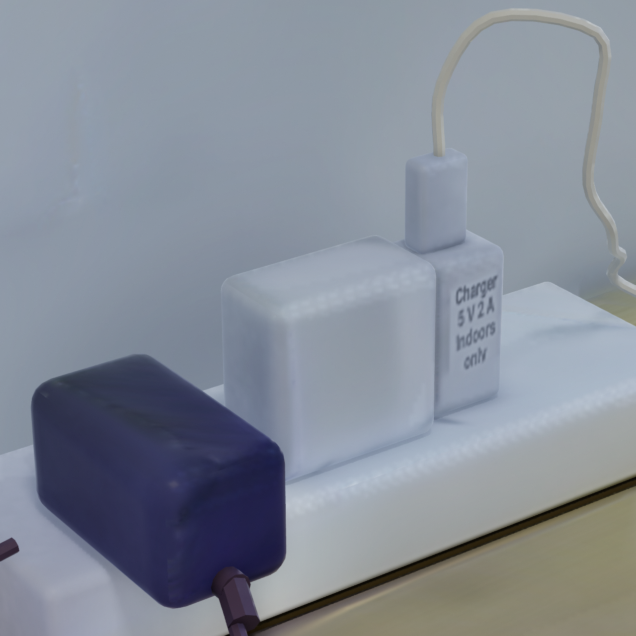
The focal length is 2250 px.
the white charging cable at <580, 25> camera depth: 529mm
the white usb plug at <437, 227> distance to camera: 549mm
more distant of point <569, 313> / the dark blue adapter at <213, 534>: Point <569, 313>
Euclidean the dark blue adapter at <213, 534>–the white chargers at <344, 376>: 68mm
